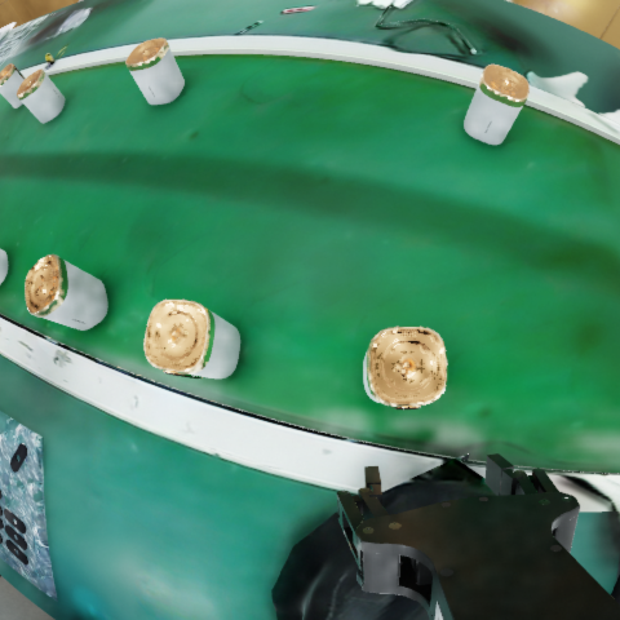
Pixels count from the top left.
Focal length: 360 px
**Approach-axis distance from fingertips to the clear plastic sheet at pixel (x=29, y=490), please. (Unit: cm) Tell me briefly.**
Approx. 7.0 centimetres.

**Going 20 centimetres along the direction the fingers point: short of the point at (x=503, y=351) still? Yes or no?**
No

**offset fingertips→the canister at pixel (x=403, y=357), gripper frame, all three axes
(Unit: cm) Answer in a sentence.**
Move the gripper 1.3 centimetres to the left, 6.3 centimetres up and 4.0 centimetres forward.

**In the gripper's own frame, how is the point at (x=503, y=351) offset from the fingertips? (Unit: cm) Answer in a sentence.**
Using the gripper's own axes, the move from the fingertips to the point at (x=503, y=351) is 8.8 centimetres to the right, 5.7 centimetres up and 11.5 centimetres forward.

